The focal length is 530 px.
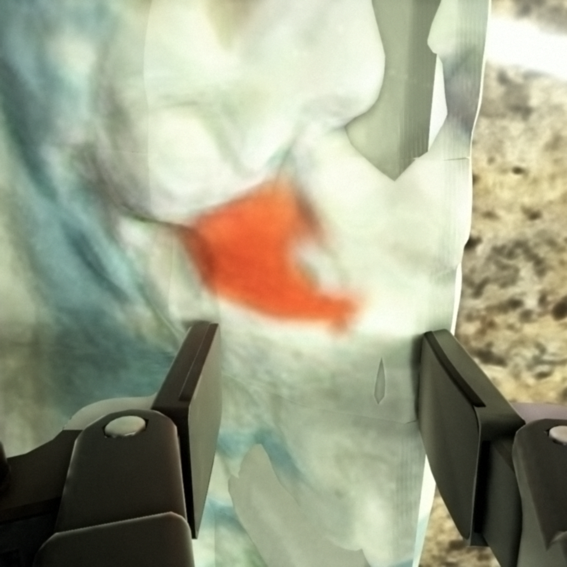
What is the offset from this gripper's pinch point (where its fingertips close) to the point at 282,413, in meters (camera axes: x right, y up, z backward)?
(-0.008, -0.011, -0.006)

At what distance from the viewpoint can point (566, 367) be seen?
6.03 inches

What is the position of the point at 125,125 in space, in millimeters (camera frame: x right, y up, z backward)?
(-30, 30, -100)

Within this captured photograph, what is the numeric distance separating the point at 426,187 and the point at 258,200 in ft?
0.10

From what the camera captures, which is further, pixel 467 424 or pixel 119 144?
pixel 119 144

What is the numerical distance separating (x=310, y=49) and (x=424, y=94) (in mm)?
21

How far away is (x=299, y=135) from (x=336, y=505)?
8.1 centimetres

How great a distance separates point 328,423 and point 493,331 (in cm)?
6.4

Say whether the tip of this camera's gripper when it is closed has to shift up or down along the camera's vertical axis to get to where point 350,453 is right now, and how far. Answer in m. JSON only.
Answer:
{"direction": "down", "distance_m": 0.018}

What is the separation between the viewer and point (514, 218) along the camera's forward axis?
0.464 feet

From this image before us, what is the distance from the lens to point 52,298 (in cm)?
13.5

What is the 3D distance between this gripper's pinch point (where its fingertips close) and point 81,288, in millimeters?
61

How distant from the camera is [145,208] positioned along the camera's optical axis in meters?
0.10

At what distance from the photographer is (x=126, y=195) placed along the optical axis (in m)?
0.10

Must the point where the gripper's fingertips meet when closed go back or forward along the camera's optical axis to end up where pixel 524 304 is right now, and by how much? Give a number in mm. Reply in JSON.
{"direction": "forward", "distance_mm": 35}

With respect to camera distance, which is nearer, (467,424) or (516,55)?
(467,424)

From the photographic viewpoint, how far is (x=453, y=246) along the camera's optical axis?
9.6 cm

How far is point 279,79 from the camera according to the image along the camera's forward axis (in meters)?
0.09

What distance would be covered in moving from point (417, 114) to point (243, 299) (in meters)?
0.05

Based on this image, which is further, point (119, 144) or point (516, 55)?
point (516, 55)

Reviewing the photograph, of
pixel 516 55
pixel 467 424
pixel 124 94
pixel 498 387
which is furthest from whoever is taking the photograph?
pixel 498 387

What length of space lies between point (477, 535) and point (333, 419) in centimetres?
4.1

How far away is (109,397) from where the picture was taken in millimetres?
141

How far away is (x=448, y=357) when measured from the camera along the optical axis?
0.09 metres

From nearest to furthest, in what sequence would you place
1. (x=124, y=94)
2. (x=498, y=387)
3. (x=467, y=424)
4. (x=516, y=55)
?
(x=467, y=424) → (x=124, y=94) → (x=516, y=55) → (x=498, y=387)

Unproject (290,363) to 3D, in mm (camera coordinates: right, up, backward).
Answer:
(2, -17, -110)

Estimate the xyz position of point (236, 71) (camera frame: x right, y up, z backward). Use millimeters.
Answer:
(-8, 37, -94)
